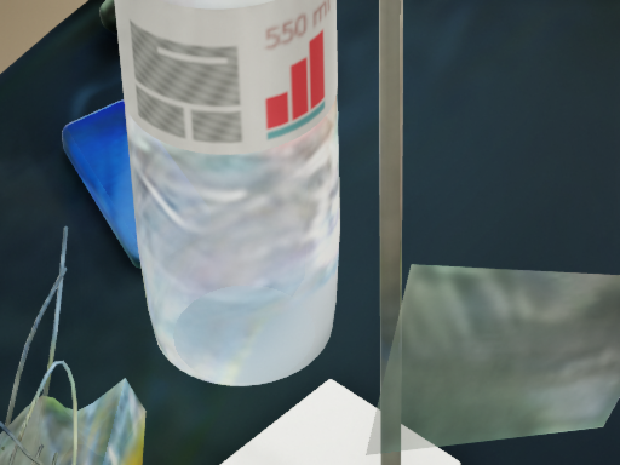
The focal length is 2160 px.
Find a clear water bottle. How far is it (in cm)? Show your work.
Pixel: (205, 158)
Endpoints: (133, 193), (338, 190)
Size in the image = √((338 - 133)² + (193 - 190)²) = 205 px
Real size ≈ 6.4 cm
Distance from the camera = focal length · real size / size in the image = 2160 · 6.4 / 205 = 67.4 cm
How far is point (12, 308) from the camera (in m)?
0.749
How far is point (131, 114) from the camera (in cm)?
65.6
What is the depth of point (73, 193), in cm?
79.5
